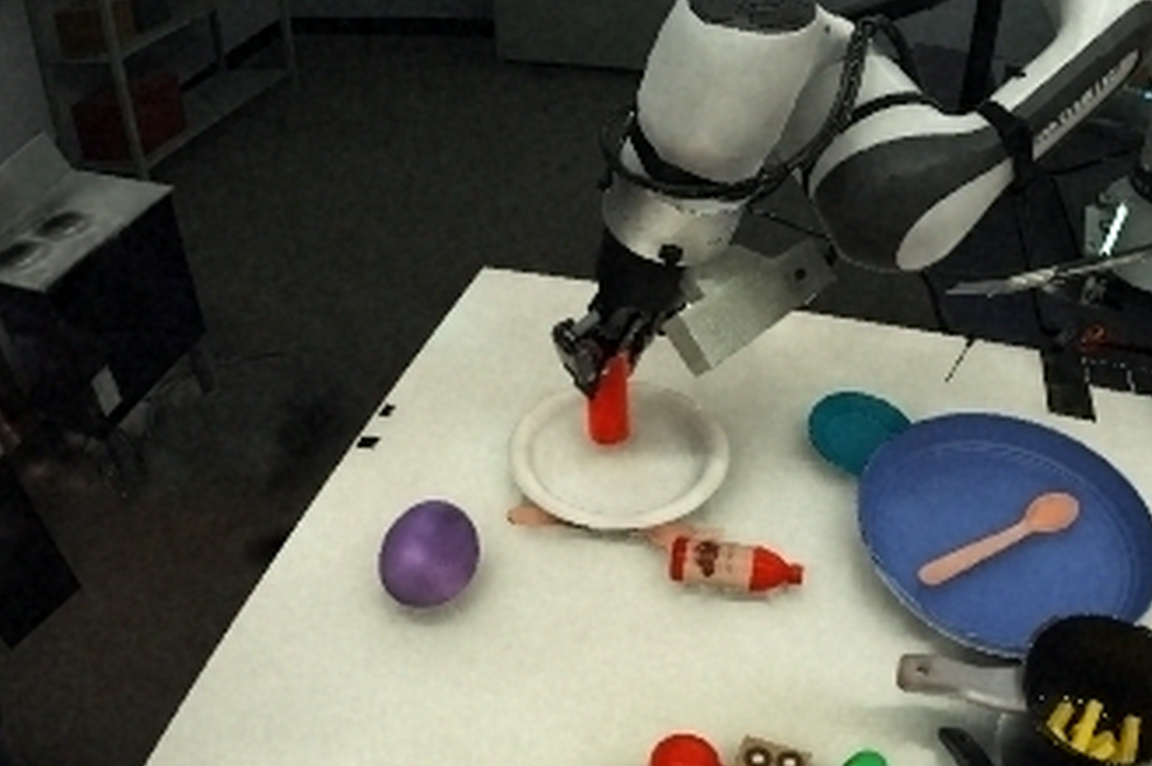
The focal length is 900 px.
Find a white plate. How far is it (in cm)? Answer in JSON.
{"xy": [551, 466], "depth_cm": 72.5}
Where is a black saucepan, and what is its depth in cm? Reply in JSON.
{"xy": [1059, 659], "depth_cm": 54.7}
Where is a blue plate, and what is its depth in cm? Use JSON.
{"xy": [982, 463], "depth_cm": 74.2}
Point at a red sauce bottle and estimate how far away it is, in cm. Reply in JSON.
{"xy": [600, 431], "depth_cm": 72.9}
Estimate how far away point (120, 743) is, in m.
1.242
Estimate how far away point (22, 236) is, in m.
1.506
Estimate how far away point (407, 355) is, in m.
2.105
